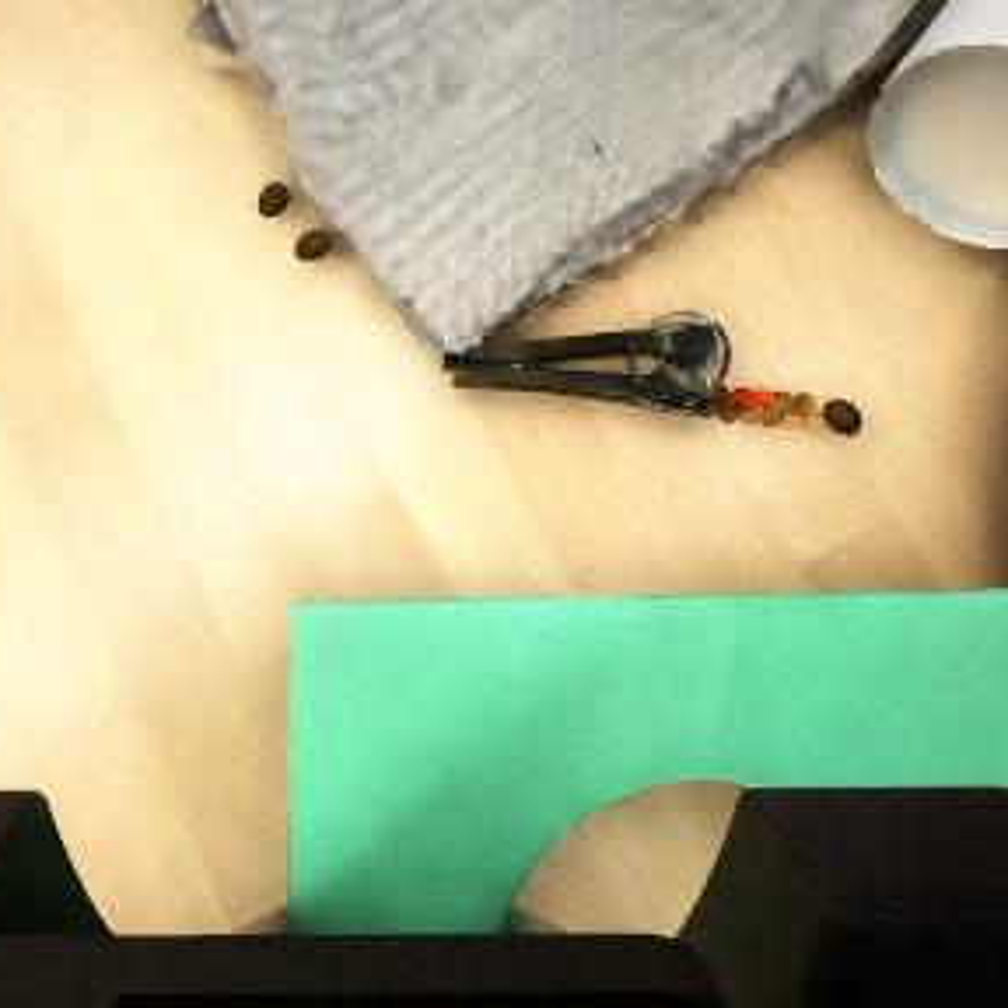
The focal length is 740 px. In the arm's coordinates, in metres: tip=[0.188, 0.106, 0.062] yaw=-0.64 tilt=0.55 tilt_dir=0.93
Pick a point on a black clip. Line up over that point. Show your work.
Black clip: at (673, 383)
Going straight down, the gripper lands at: (394, 885)
Offset right in the image ≈ 0.068 m
Offset up in the image ≈ 0.116 m
Image right, in the arm's axes = (cos(yaw), sin(yaw)) = (cos(-0.64), sin(-0.64)) = (0.802, -0.597)
Image up, in the arm's axes = (-sin(yaw), cos(yaw)) = (0.597, 0.802)
Move = offset right · image right + offset up · image up = 0.068 · (0.802, -0.597) + 0.116 · (0.597, 0.802) = (0.124, 0.052) m
Goal = tip + move = (0.188, 0.106) + (0.124, 0.052) = (0.312, 0.158) m
Distance to move = √(0.124² + 0.052²) = 0.134 m
Lined up before moving (within 0.02 m)? 0.134 ≥ 0.02, so no
